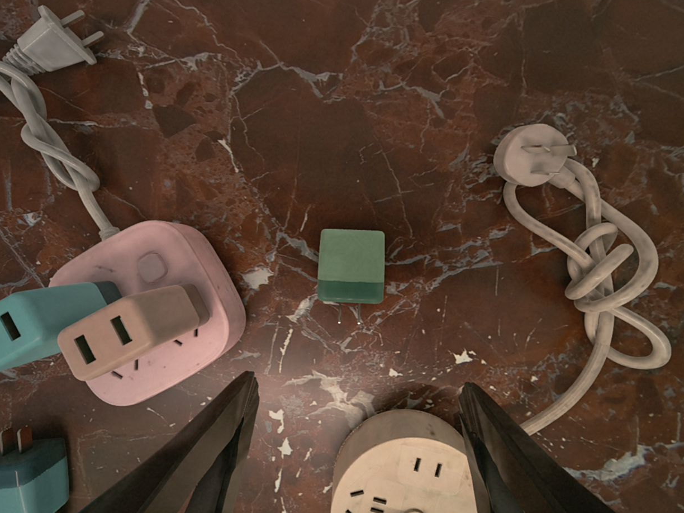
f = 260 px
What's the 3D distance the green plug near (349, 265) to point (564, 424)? 19.0 cm
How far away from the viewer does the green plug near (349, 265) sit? 15.5 cm
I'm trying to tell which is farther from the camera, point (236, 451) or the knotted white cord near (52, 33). The knotted white cord near (52, 33)
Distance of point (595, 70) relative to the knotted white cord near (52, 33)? 36.2 cm
